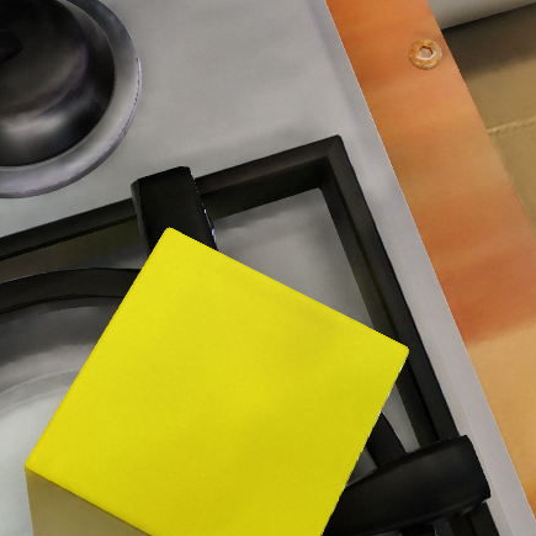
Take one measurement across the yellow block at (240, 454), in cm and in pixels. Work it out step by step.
Actual size: about 4.0 cm
Opposite edges: (81, 368), (336, 506)
Apparent size = sqrt((336 - 81)^2 + (506 - 368)^2) = 290 px
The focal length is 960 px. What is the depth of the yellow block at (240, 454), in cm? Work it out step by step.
Distance = focal length * actual size / apparent size = 960 * 4.0 / 290 = 13.2 cm
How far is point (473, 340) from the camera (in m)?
0.199
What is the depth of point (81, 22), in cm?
19.1
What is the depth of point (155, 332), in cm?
13.7
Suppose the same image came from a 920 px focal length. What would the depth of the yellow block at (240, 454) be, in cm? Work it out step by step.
Distance = focal length * actual size / apparent size = 920 * 4.0 / 290 = 12.7 cm
